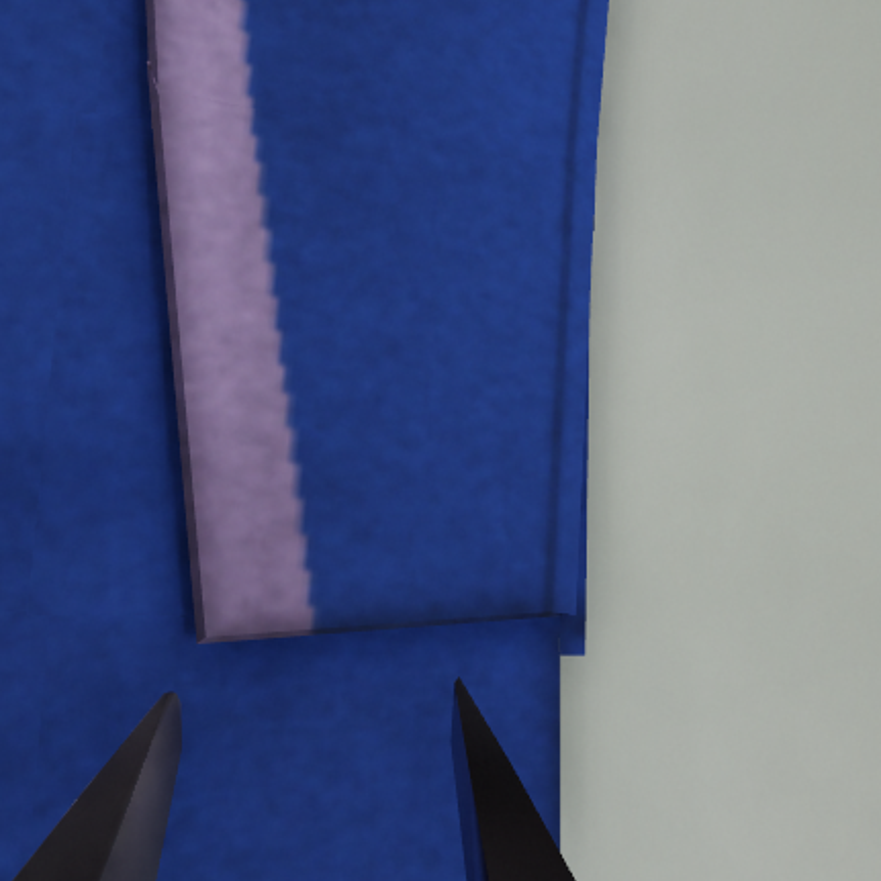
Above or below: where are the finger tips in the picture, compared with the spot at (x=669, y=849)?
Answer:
Above
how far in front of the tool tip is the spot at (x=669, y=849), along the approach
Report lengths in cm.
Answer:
3.4 centimeters
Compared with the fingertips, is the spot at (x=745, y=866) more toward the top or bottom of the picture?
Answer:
Bottom
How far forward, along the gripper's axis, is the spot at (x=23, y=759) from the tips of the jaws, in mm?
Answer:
20 millimeters
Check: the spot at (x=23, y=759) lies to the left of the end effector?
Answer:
Yes
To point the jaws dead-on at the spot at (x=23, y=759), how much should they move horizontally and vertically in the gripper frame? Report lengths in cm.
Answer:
Left 4.2 centimeters, then down 2.8 centimeters
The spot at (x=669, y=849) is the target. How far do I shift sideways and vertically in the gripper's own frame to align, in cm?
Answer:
Right 5.6 centimeters, then down 6.2 centimeters
